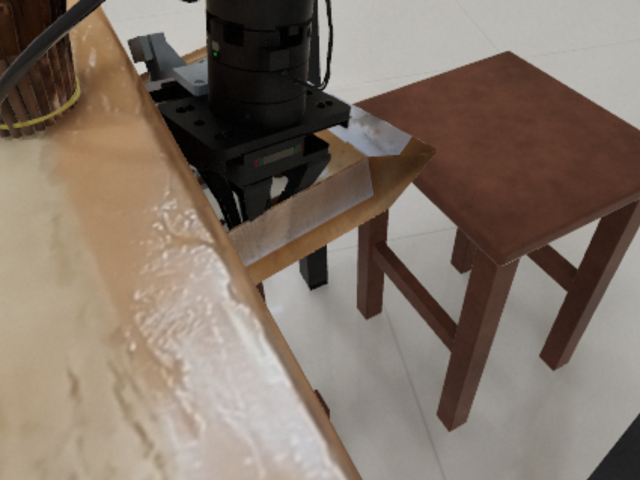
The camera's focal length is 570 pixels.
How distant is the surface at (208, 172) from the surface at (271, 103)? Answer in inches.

I get 3.0 inches.

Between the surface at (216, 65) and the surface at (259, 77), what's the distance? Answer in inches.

That's roughly 1.0 inches.

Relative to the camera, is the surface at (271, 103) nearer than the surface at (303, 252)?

yes

